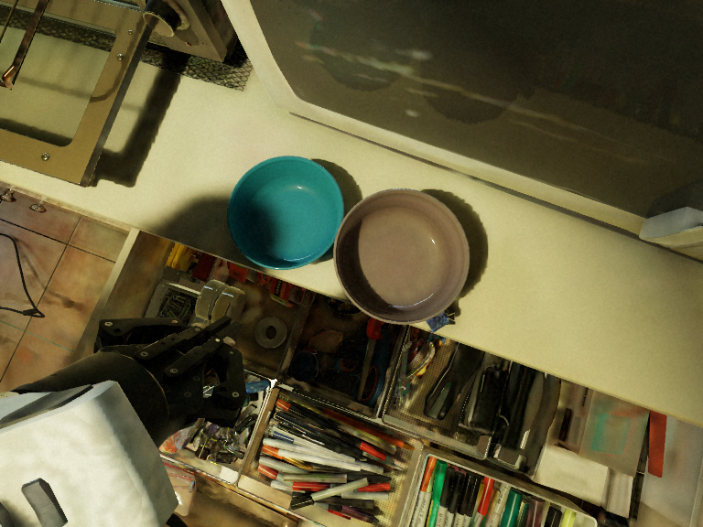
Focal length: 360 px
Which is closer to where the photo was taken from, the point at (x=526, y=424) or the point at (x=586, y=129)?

The point at (x=586, y=129)

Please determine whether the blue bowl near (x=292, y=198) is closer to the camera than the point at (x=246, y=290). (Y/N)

Y

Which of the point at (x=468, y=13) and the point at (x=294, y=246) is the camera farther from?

The point at (x=294, y=246)

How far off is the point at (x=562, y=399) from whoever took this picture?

19.6 inches

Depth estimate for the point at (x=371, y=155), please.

16.1 inches

